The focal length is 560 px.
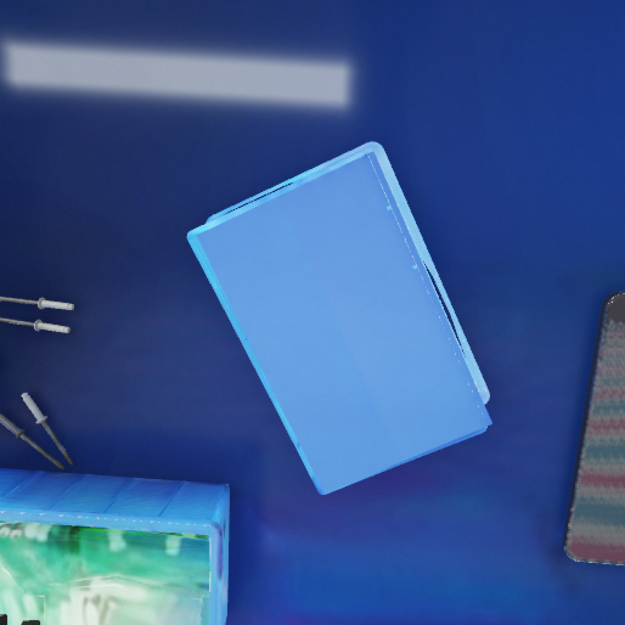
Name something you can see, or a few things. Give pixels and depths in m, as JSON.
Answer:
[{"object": "blue plastic bin", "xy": [327, 293], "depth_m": 0.245}]

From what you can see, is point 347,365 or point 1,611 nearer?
point 347,365

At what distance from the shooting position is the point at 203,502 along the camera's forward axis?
292 mm

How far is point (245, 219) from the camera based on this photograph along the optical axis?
0.24 m

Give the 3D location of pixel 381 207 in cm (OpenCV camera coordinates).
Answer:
(3.0, -4.5, 23.7)

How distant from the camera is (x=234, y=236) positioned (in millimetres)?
245

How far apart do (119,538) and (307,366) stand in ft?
0.42

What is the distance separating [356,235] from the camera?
0.24 meters

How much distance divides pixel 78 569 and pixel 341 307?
0.594 ft

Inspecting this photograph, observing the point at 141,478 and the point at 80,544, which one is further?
the point at 141,478

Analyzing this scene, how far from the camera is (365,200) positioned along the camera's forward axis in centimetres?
23.7

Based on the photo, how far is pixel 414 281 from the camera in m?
0.24

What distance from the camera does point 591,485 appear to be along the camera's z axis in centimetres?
28.8

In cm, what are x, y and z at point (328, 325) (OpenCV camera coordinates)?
(0.8, 0.6, 24.7)

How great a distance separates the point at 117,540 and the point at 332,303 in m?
0.16

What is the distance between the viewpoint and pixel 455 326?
0.947 ft

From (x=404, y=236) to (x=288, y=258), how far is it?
0.05m

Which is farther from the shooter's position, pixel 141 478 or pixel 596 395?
pixel 141 478
